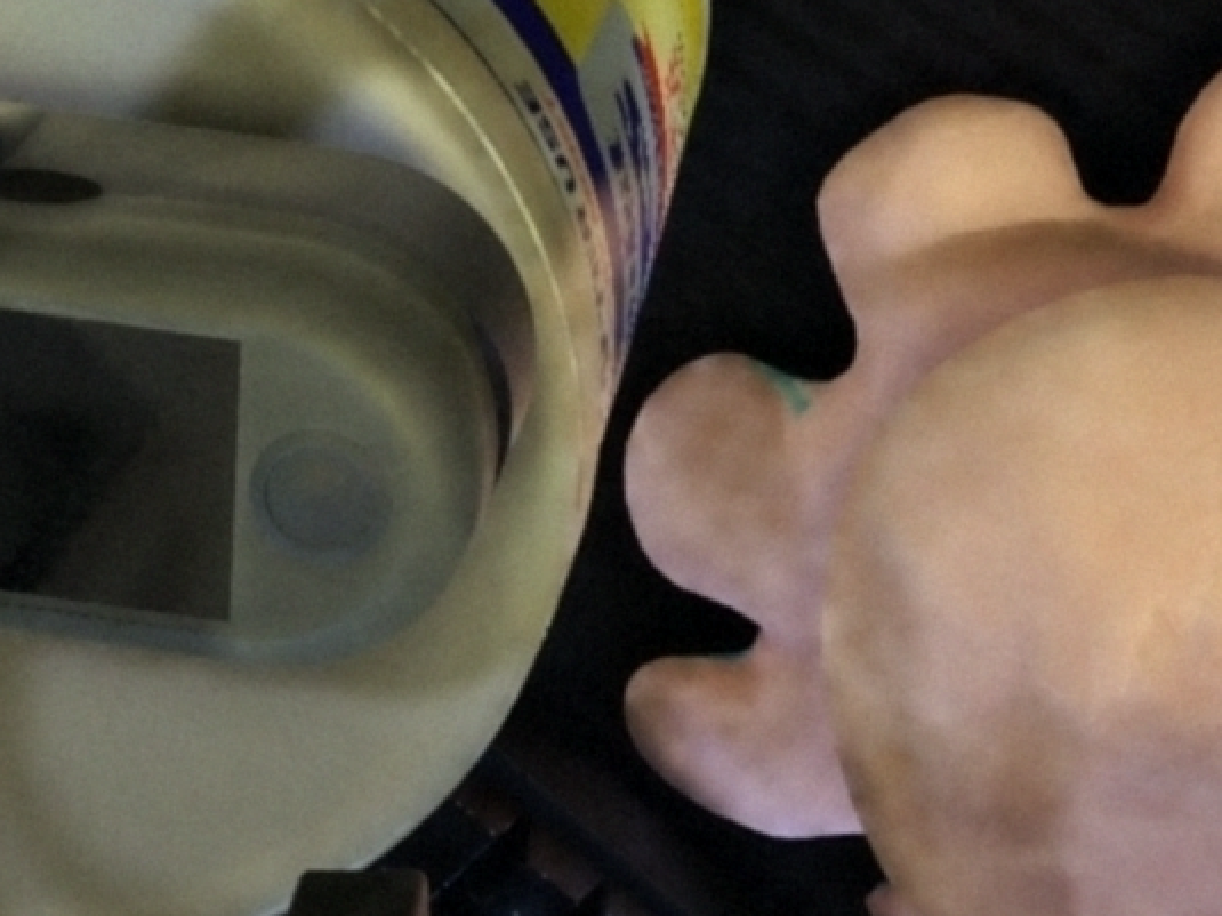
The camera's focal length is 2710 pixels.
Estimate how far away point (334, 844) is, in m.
0.260
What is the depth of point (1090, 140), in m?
0.439
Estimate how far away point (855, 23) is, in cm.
43.4
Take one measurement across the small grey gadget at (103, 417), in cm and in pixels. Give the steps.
True size ≈ 4.5 cm
Edge pixels: (73, 639), (145, 121)
Apparent size = √((145 - 73)² + (639 - 121)²) = 523 px
